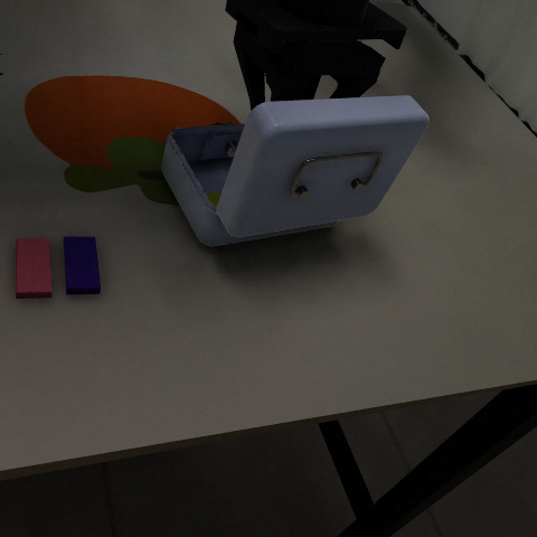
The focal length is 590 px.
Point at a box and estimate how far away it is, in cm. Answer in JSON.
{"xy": [256, 172], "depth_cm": 33.6}
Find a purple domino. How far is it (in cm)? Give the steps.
Pixel: (82, 250)
Endpoints: (65, 266), (98, 264)
Size in the image = sqrt((98 - 65)^2 + (266 - 264)^2) = 33 px
Physical size: about 2.1 cm
Depth = focal length * physical size / size in the image = 590 * 2.1 / 33 = 37.5 cm
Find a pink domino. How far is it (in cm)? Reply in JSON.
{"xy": [38, 269], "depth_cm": 36.3}
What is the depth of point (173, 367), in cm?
34.9
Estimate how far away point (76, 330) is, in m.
0.349
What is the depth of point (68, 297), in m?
0.363
